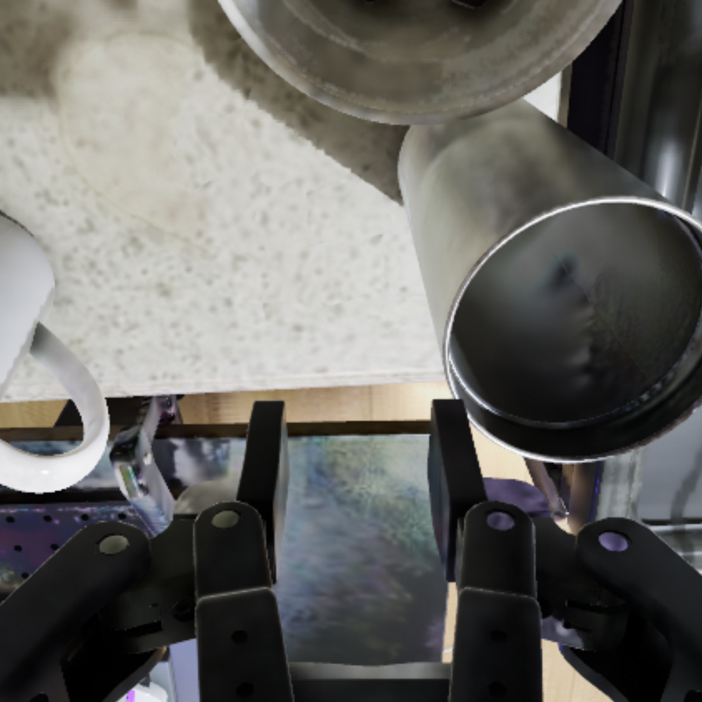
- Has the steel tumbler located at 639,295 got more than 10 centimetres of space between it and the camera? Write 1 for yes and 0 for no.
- 1
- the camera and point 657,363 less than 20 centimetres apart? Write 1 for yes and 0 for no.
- 0
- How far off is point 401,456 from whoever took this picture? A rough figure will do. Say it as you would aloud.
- Fifty-three centimetres
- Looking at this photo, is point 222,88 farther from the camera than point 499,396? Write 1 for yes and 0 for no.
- 1
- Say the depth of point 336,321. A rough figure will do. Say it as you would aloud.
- Forty-one centimetres
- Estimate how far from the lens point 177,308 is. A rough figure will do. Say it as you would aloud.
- Forty-one centimetres
